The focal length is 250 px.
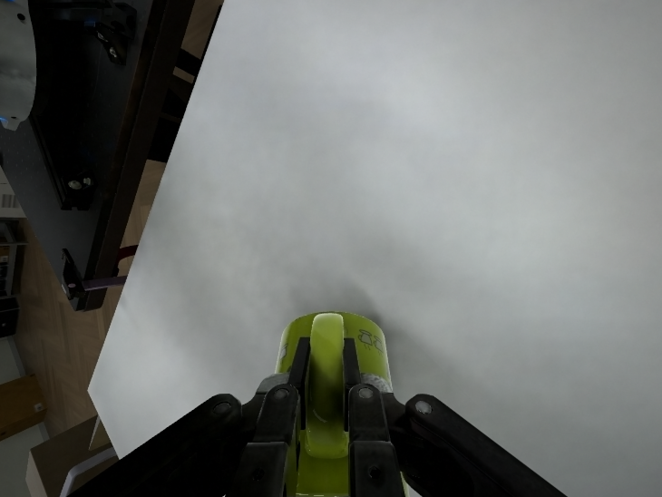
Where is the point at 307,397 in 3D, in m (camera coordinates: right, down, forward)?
(-0.010, 0.064, 0.107)

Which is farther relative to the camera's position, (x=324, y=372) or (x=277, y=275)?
(x=277, y=275)

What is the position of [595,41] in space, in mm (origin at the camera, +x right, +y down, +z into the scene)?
(150, -118, 139)

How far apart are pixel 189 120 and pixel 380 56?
0.251 m

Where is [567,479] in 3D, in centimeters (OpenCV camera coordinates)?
(15.9, 15.5, 16.5)

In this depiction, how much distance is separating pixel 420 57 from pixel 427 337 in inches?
8.45

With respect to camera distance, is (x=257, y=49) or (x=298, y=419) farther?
(x=257, y=49)

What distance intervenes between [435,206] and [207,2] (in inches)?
71.97

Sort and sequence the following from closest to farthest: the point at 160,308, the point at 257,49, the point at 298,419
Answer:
the point at 298,419 → the point at 257,49 → the point at 160,308

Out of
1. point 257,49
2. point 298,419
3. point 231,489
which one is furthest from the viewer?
point 257,49

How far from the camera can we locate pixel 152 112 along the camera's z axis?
33.8cm

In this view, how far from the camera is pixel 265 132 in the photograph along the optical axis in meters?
0.263

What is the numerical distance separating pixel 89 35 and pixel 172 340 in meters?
0.439

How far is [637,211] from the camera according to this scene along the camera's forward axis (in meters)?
0.137

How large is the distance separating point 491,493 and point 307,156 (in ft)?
0.789

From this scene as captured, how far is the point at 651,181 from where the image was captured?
13.3cm

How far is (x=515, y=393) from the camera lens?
0.572ft

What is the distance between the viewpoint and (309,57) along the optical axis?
22.9 cm

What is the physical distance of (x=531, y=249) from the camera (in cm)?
16.2

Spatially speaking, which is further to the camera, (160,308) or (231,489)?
(160,308)

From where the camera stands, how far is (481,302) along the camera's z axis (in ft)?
0.589

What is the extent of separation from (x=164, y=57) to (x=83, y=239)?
0.314 m

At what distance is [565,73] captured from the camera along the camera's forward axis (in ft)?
0.479
